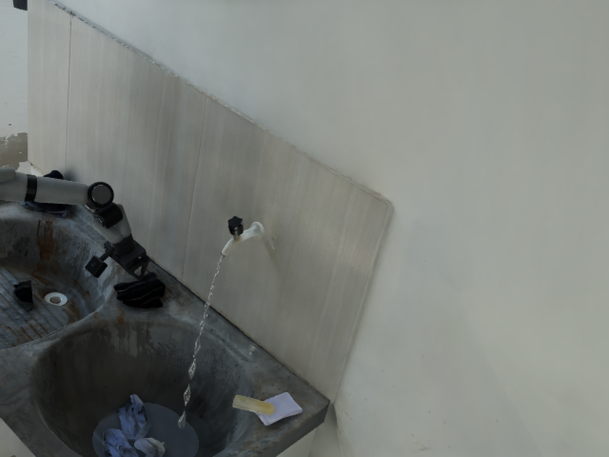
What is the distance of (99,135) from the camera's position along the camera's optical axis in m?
2.140

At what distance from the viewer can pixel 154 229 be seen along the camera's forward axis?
2.093 metres

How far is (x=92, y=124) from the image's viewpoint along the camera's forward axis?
2.145 meters

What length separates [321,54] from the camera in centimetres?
153.5

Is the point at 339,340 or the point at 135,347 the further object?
the point at 135,347

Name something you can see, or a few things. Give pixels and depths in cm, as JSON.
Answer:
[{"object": "white wall tap", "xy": [254, 228], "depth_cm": 178.4}, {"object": "pale blue sock", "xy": [112, 447], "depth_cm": 184.8}, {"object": "black sock", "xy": [129, 291], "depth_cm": 203.1}, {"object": "pale lilac soap block", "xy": [287, 409], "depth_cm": 177.5}]

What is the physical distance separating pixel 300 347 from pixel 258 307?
0.489 feet

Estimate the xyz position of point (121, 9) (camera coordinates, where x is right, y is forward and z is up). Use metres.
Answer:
(-0.455, 1.918, 0.545)

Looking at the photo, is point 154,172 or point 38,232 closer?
point 154,172

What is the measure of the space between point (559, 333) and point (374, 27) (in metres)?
0.647

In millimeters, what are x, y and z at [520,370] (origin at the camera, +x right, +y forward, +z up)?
(403, 1437, -265)

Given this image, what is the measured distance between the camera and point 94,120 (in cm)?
213.4

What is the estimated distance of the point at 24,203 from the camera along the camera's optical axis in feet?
7.454

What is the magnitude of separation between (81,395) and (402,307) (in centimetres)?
86.9

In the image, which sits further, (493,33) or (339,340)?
(339,340)

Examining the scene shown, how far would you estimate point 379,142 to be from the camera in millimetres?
1502

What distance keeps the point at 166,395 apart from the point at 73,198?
1.883 feet

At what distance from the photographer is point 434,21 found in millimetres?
1344
